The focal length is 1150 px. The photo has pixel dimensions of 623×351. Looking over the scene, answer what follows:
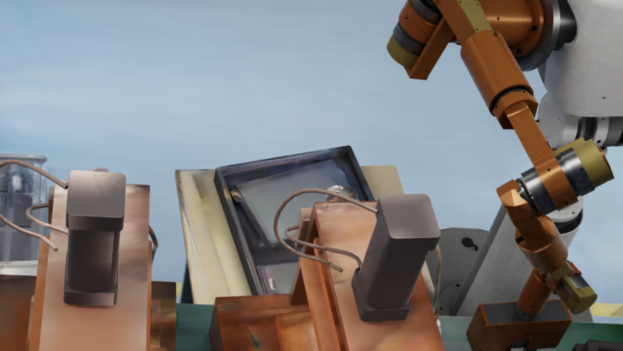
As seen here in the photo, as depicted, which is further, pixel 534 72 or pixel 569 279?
pixel 534 72

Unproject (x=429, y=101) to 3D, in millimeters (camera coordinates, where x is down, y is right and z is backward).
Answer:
(-233, 372, -3626)

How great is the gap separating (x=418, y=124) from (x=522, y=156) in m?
0.335

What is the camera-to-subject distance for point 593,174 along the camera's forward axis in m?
1.470

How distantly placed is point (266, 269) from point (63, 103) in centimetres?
128.9

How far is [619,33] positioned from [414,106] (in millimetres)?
1735

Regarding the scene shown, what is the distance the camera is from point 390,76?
3676mm

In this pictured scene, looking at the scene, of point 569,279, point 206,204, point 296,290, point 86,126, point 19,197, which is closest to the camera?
point 569,279

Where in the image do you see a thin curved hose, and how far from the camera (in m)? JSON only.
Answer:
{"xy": [438, 253], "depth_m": 1.960}

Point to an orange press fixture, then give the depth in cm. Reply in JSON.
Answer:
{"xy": [354, 257], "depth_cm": 167.4}

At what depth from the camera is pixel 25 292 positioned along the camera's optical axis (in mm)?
1855

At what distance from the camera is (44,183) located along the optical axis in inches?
116.19

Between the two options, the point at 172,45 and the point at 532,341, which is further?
the point at 172,45

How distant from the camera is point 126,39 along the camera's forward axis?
11.721 ft

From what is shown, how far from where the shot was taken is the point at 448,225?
10.770 ft

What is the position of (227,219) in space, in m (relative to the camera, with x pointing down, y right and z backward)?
(0.093, -0.178, -2.412)

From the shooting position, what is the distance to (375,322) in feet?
5.342

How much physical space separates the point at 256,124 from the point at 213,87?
19.0 cm

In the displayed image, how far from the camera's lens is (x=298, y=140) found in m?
3.408
